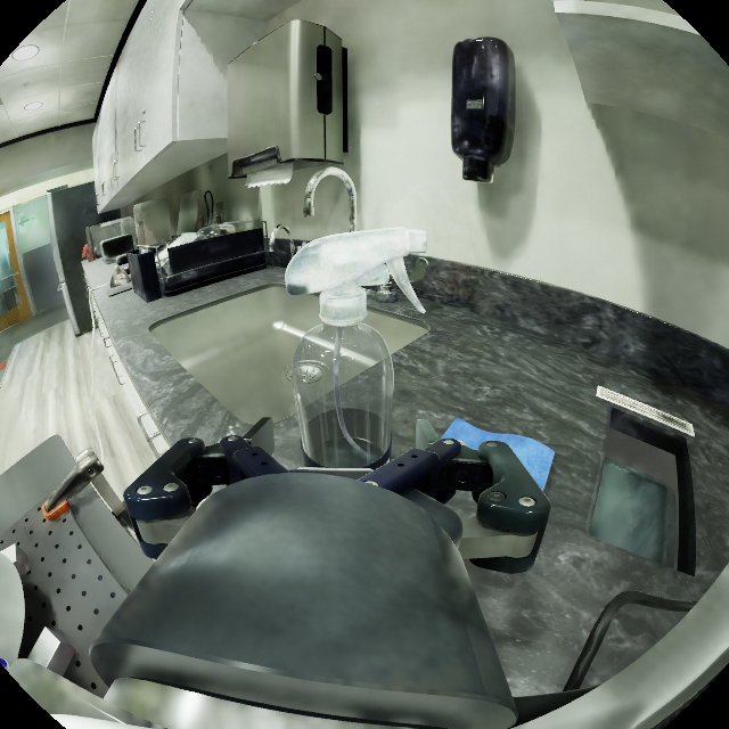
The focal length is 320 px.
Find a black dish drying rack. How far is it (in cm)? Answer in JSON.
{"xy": [186, 264], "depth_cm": 84.3}
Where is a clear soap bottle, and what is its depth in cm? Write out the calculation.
Location: (351, 399)
Opposite edges: (293, 396), (392, 396)
Apparent size = 392 - 293 = 99 px
True size ≈ 6.9 cm
Distance = focal length * true size / apparent size = 320 * 6.9 / 99 = 22.3 cm
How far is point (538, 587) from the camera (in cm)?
18.1
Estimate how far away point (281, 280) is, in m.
0.898
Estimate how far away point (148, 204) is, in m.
1.391
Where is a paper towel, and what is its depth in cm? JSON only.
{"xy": [279, 173], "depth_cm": 68.3}
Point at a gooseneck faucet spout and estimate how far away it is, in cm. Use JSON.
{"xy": [351, 190], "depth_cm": 65.6}
